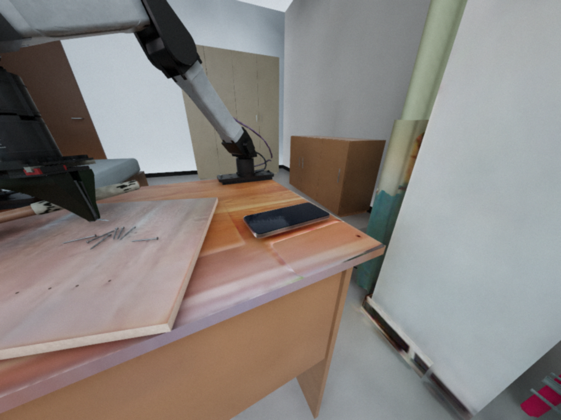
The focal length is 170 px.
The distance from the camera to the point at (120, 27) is 29.3 cm.
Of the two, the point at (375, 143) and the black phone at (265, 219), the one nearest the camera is the black phone at (265, 219).
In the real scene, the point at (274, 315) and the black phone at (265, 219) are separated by 16.4 cm, point to point.
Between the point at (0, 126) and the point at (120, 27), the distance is 23.0 cm.
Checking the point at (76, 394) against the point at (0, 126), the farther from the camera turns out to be the point at (0, 126).
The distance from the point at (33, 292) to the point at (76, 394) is 11.7 cm.
